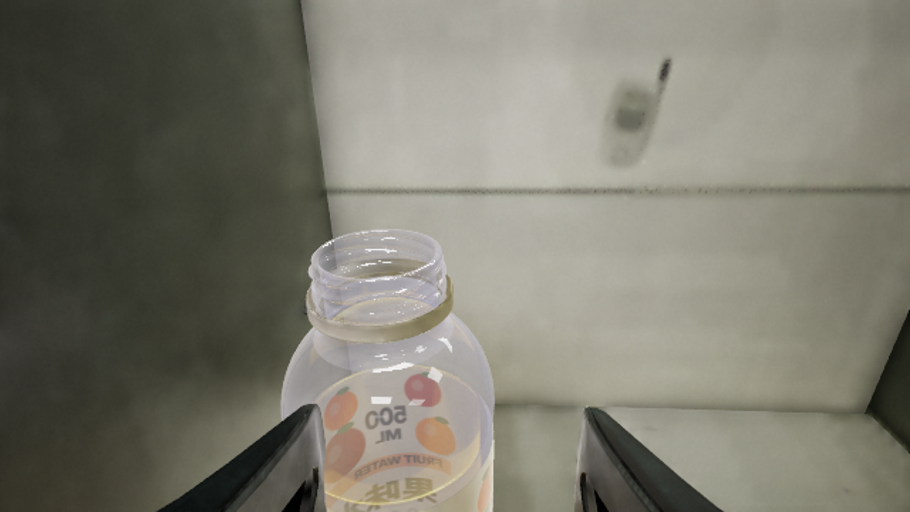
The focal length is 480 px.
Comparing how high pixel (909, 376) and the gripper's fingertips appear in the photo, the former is higher.
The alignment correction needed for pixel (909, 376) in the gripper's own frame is 0.289 m right and 0.122 m down.
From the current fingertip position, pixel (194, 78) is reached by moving 0.085 m left, 0.061 m up and 0.094 m forward.
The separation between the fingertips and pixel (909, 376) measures 0.357 m.
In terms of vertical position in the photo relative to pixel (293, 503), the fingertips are further up.
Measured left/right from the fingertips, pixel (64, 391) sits 0.089 m left.
